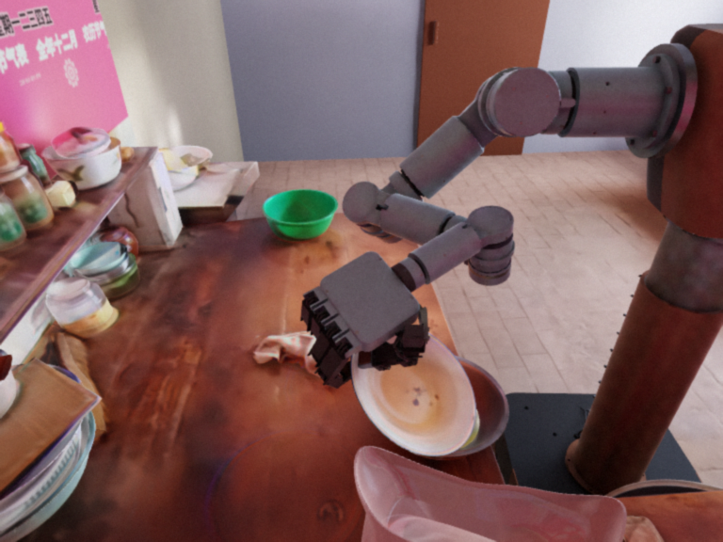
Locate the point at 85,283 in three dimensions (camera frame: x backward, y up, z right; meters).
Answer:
(-1.072, -0.029, -0.620)

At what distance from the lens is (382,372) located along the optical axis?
682 mm

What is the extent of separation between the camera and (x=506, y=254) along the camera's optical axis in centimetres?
66.9

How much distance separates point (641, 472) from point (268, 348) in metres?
0.93

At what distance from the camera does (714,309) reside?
867mm

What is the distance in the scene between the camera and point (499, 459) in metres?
1.39

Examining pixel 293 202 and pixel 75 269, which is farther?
pixel 293 202

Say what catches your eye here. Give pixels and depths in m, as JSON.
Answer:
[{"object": "green bowl", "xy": [291, 208], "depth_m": 1.467}, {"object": "brown rectangular slab", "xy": [62, 404], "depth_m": 0.678}, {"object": "small round container", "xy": [75, 295], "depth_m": 1.048}]

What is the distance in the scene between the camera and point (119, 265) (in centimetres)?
115.8

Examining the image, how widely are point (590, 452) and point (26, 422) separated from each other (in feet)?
3.80

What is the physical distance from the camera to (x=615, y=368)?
40.82 inches

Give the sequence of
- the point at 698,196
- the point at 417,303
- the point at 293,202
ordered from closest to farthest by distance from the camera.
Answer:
the point at 417,303 < the point at 698,196 < the point at 293,202

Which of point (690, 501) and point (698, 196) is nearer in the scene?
point (690, 501)

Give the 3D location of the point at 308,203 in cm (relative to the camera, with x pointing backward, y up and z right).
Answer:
(-147.2, 20.8, -16.4)

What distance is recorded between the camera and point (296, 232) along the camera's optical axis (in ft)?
4.32

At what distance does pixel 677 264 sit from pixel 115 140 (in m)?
1.25

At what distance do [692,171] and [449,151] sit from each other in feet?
1.20

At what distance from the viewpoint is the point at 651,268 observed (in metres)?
0.93
